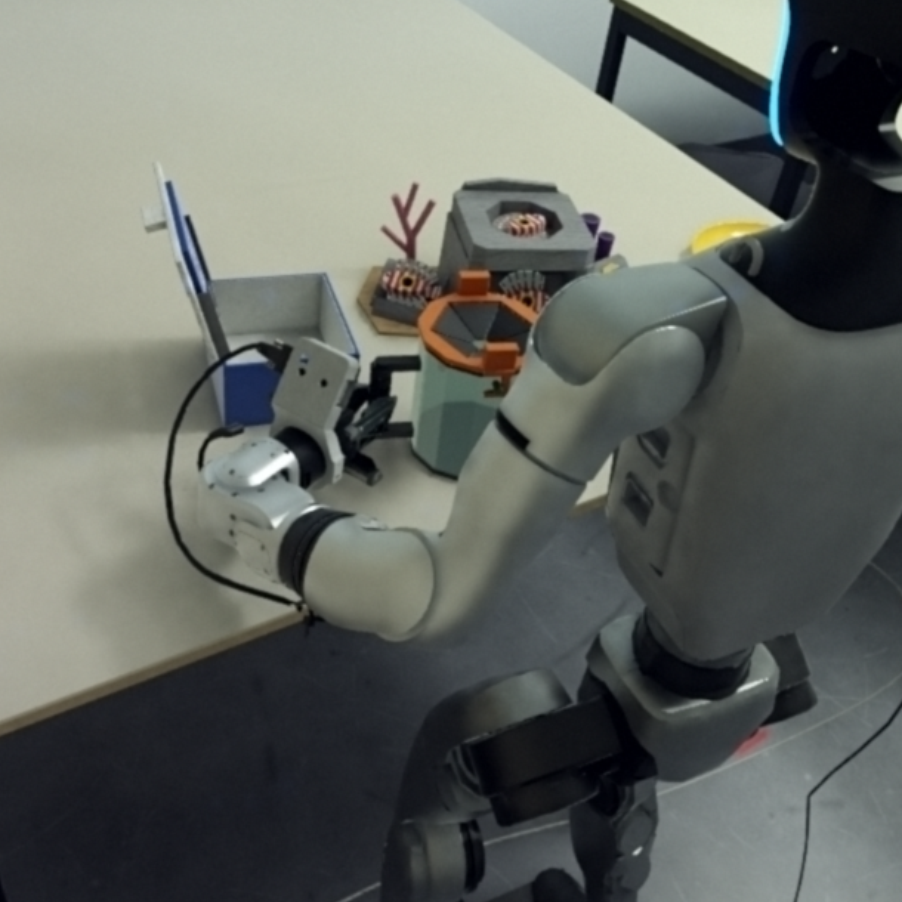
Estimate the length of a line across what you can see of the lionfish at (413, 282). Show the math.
True size ≈ 6.0 cm
Edges: (383, 275), (440, 290)
Apparent size = √((440 − 383)² + (290 − 275)²) = 59 px
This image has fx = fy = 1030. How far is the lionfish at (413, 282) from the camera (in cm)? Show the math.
Depth = focal length × true size / apparent size = 1030 × 6.0 / 59 = 104.7 cm
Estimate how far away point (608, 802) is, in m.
1.12
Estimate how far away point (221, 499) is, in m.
0.70
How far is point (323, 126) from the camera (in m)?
1.39
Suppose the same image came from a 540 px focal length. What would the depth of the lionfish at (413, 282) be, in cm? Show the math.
Depth = focal length × true size / apparent size = 540 × 6.0 / 59 = 54.9 cm
